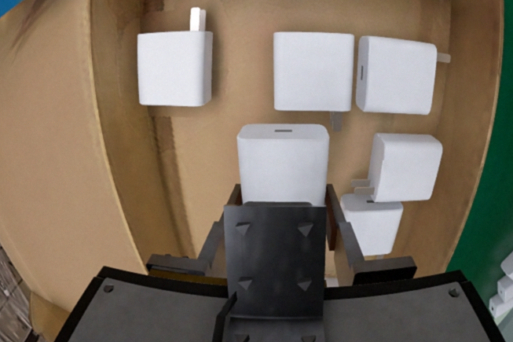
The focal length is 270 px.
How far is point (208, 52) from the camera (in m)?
0.17
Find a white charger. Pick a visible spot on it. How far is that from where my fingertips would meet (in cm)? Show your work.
Where the fingertips would meet: pixel (283, 195), depth ≈ 17.4 cm
White charger: pixel (322, 67), depth ≈ 15.6 cm
Ahead = object depth - fingertip depth = 15.6 - 17.4 = -1.8 cm
Right of the fingertips ≈ 2.4 cm
Down from the fingertips ≈ -8.1 cm
Straight-line distance = √(ahead² + right² + down²) = √((-1.8)² + 2.4² + (-8.1)²) = 8.6 cm
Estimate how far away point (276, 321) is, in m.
0.07
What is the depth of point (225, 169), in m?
0.21
